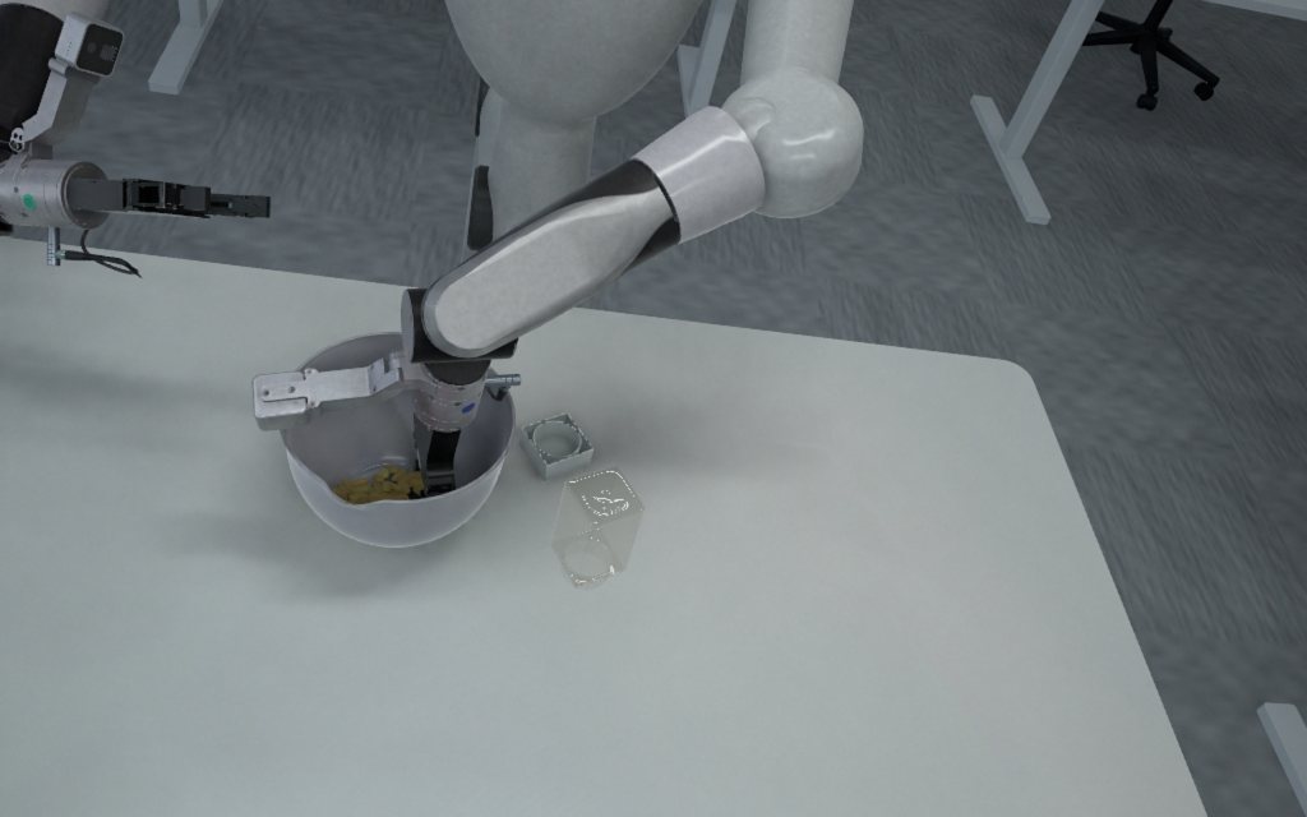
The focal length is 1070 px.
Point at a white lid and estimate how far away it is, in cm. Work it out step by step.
Position in the image: (562, 448)
Endpoints: (527, 456), (584, 435)
Apparent span = √((584 - 527)² + (456 - 435)²) = 61 px
Actual span ≈ 6.4 cm
Depth = focal length × actual span / apparent span = 1070 × 6.4 / 61 = 112.3 cm
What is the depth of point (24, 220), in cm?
90.9
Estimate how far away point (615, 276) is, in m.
0.836
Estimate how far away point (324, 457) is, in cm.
103.4
